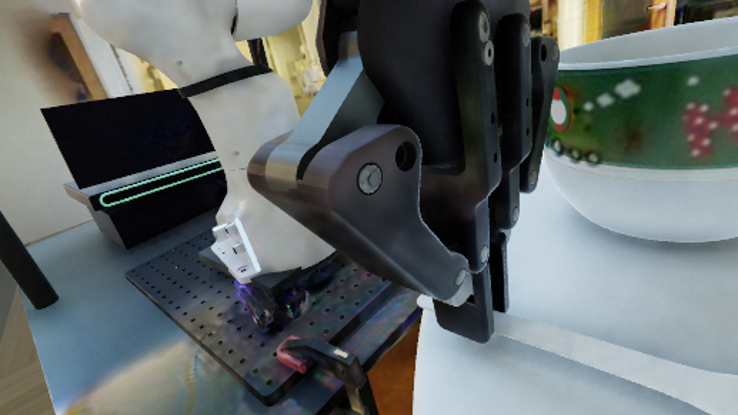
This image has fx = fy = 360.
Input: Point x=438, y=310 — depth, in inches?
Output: 5.5
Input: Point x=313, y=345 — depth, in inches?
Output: 13.3
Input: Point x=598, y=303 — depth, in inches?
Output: 6.0
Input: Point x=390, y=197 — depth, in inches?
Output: 2.6
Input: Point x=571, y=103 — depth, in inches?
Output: 6.5
